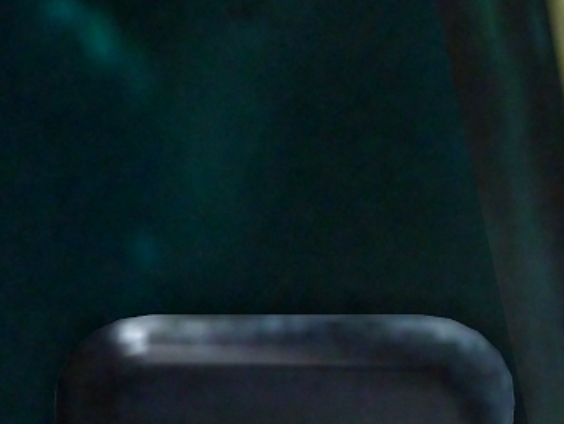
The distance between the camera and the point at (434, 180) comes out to 12.7 centimetres.
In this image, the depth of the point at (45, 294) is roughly 13.2 centimetres.
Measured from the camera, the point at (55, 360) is 13.5 centimetres away.
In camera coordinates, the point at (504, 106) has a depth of 12.4 centimetres.
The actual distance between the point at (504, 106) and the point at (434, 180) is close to 1.0 centimetres.
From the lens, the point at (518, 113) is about 12.4 centimetres away.
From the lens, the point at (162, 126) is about 12.5 centimetres away.
